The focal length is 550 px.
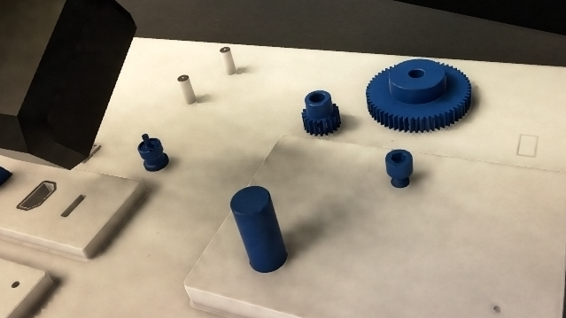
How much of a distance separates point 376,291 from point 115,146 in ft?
0.675

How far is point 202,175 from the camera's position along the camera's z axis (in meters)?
0.316

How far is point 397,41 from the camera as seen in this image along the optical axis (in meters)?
0.401

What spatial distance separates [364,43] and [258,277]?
0.230 meters

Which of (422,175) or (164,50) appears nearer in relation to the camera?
(422,175)

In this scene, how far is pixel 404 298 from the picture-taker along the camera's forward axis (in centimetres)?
21.4

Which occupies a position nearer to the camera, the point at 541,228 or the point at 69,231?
the point at 541,228

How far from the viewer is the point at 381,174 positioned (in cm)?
26.9

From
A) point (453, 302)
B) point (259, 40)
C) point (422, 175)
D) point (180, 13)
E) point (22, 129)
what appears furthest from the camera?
point (180, 13)

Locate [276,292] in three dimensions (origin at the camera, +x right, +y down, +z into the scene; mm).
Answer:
(-2, 55, 229)

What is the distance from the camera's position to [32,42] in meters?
0.179

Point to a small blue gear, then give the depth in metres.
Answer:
(326,119), 0.318 metres

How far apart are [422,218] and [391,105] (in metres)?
0.093

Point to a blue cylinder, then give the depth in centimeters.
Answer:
(257, 232), 22.2 centimeters

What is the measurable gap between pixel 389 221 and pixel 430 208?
0.020 meters

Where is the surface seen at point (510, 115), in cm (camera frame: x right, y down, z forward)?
(12.9, -2.5, 30.4)

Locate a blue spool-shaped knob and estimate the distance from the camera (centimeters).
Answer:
[157, 163], 32.6 centimeters

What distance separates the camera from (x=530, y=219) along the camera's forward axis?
230 millimetres

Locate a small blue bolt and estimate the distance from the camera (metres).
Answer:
(399, 161), 0.258 metres

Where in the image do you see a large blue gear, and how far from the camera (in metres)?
[416,104], 0.312 metres

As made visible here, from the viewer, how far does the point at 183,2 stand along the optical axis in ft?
1.736

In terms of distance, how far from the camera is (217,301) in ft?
0.781
